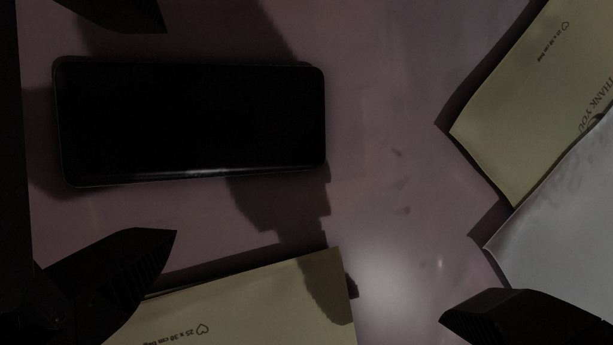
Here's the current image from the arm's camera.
The black phone at pixel (170, 134) is how far from the camera? Approximately 212 mm
How much distance separates the camera from the point at (187, 115)? Approximately 212 mm
What distance separates the point at (594, 288) from the camera? Approximately 320 mm
Based on this photo, what's the distance between the black phone at pixel (170, 134) and the point at (594, 288)? Approximately 433 mm
Which is farther out, the point at (299, 168) or the point at (598, 93)? The point at (598, 93)
Is the point at (558, 24) further away from the camera than the point at (258, 76)? Yes
